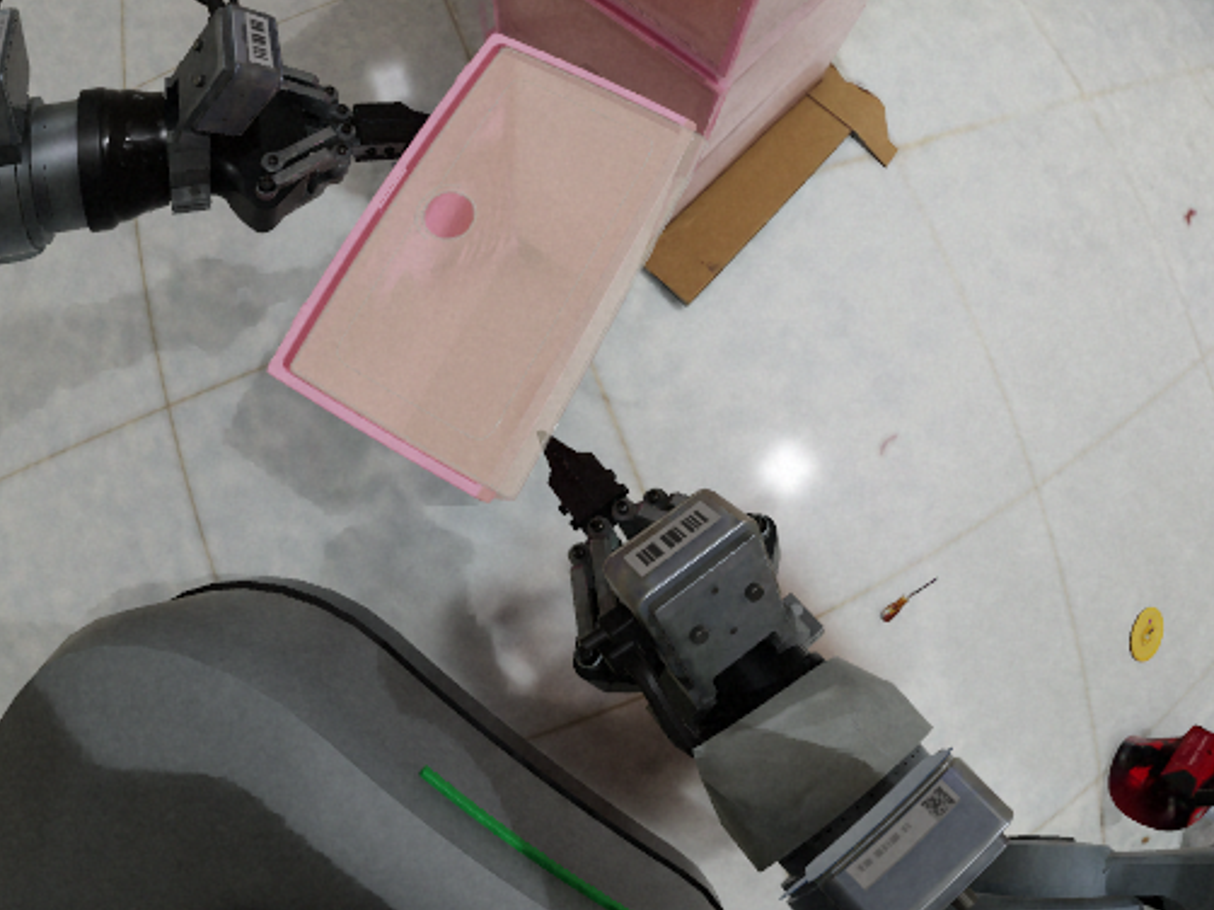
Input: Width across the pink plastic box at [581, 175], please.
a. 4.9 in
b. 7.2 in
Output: a
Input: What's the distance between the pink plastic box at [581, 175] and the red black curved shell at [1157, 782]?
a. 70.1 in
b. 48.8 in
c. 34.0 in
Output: c
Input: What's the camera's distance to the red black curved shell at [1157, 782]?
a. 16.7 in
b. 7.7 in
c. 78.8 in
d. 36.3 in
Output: a
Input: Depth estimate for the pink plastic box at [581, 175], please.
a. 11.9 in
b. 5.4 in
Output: a
